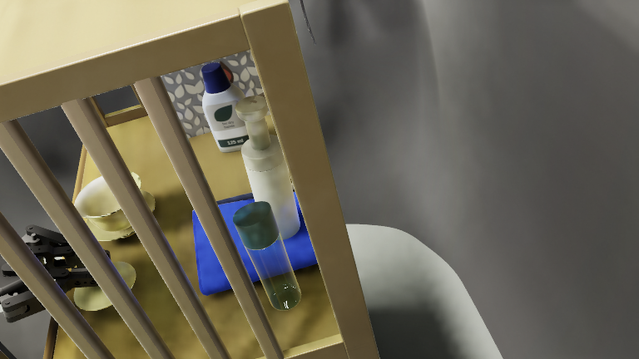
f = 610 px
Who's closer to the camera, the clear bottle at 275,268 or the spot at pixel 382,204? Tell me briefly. That would be the clear bottle at 275,268.
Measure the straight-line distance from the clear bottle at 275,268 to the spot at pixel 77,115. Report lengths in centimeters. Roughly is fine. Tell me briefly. My estimate is 28 cm.
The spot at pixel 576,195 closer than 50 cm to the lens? nope
